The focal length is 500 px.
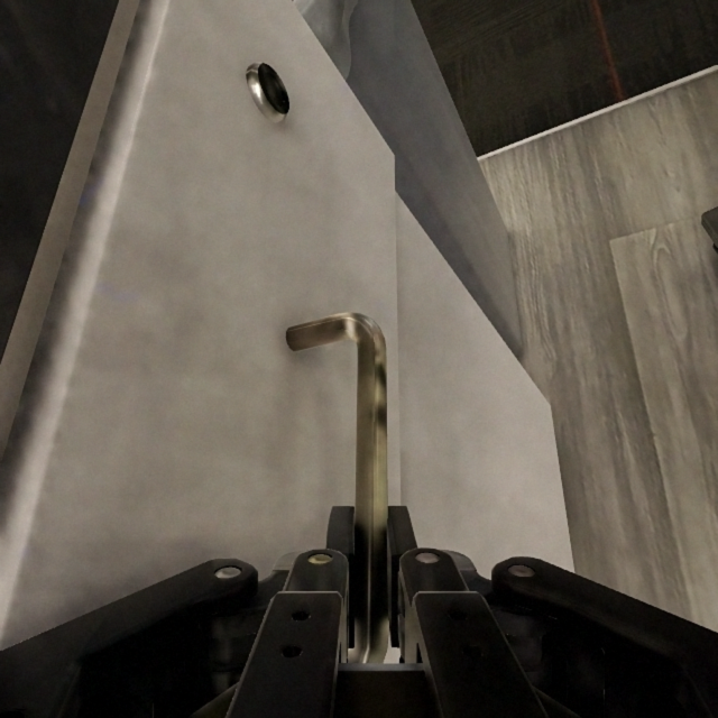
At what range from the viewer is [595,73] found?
1.047 meters

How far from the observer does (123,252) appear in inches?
4.90

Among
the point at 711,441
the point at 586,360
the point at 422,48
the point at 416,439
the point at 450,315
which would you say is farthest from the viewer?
the point at 586,360

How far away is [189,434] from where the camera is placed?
13.1 centimetres

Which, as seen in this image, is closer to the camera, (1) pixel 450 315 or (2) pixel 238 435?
(2) pixel 238 435

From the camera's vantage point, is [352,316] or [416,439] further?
[416,439]

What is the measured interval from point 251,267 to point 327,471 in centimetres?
7.8

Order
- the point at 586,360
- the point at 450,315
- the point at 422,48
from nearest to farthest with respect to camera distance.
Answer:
the point at 450,315 → the point at 422,48 → the point at 586,360

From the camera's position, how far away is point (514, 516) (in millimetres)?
454

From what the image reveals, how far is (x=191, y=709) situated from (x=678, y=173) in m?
1.064

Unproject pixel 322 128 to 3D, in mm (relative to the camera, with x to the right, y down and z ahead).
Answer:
(-17, -108, 234)

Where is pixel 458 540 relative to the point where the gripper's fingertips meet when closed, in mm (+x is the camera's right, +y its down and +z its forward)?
(61, 62, 171)

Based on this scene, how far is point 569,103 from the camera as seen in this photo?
1053 mm

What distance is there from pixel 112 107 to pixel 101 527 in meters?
0.119

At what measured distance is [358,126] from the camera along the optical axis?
273 mm

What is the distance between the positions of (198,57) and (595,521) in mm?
800

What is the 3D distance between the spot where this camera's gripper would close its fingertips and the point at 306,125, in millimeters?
175

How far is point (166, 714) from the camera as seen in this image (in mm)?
92

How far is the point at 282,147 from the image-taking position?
0.654ft

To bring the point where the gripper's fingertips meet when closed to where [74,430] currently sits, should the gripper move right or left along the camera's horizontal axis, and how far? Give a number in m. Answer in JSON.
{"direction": "left", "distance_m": 0.063}

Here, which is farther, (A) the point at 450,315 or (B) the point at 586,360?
(B) the point at 586,360

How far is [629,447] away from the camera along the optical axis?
770mm

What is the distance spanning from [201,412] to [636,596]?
778 mm

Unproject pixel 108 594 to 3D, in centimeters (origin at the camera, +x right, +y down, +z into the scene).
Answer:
(-5.2, 4.9, 10.5)

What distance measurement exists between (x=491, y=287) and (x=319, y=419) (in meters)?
0.623

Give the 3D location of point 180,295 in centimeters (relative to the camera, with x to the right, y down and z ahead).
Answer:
(-4.9, -1.7, 13.8)

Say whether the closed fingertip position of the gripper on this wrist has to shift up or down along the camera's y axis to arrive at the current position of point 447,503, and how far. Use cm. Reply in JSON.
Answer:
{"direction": "down", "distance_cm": 3.7}
